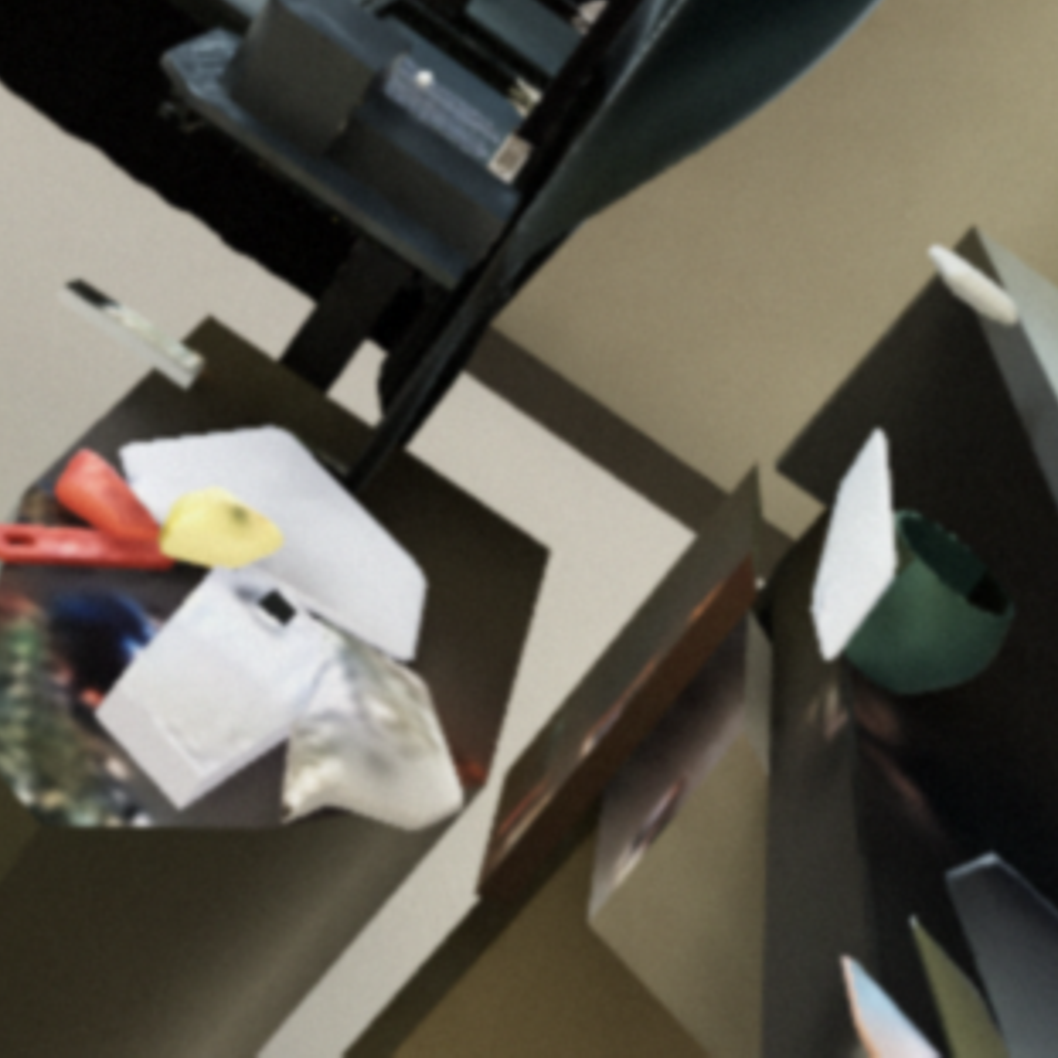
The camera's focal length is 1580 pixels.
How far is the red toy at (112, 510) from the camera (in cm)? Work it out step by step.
Actual size ≈ 6.8 cm
Opposite edges: (68, 466), (142, 540)
Size in pixels = √((142 - 68)² + (540 - 466)²) = 105 px
Distance = focal length · actual size / size in pixels = 1580 · 6.8 / 105 = 102.3 cm
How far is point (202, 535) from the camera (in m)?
0.980
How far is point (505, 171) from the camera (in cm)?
114.8
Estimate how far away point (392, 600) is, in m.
1.092
